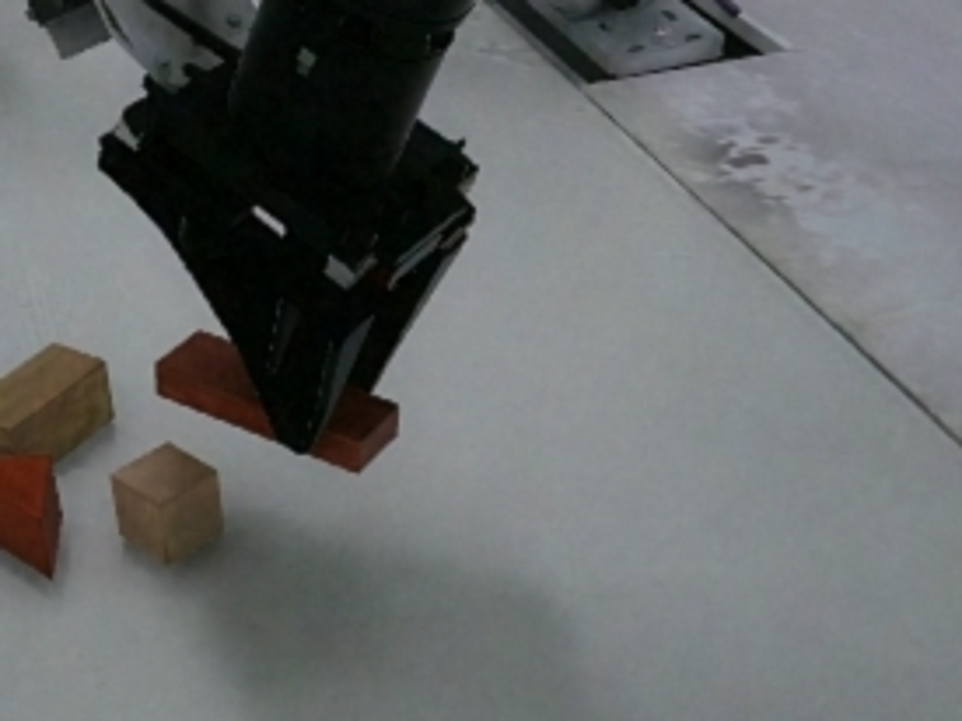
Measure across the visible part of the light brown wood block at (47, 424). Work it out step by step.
Actual size ≈ 4.0 cm
Opposite edges: (10, 372), (68, 454)
Size in the image = sqrt((68 - 10)^2 + (454 - 372)^2) = 100 px
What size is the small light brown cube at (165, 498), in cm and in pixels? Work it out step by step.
Actual size ≈ 4.0 cm
Opposite edges: (141, 455), (194, 548)
Size in the image = sqrt((194 - 141)^2 + (548 - 455)^2) = 107 px
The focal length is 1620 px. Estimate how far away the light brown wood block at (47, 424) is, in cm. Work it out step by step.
Depth = focal length * actual size / size in the image = 1620 * 4.0 / 100 = 64.8 cm
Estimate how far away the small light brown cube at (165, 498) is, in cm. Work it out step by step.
Depth = focal length * actual size / size in the image = 1620 * 4.0 / 107 = 60.6 cm
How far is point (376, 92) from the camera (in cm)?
47.6
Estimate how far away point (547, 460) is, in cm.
64.8
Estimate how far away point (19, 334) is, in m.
0.74
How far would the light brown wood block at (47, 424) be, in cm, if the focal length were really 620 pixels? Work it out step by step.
Depth = focal length * actual size / size in the image = 620 * 4.0 / 100 = 24.8 cm
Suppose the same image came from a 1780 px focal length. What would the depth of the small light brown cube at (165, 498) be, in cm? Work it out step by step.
Depth = focal length * actual size / size in the image = 1780 * 4.0 / 107 = 66.5 cm
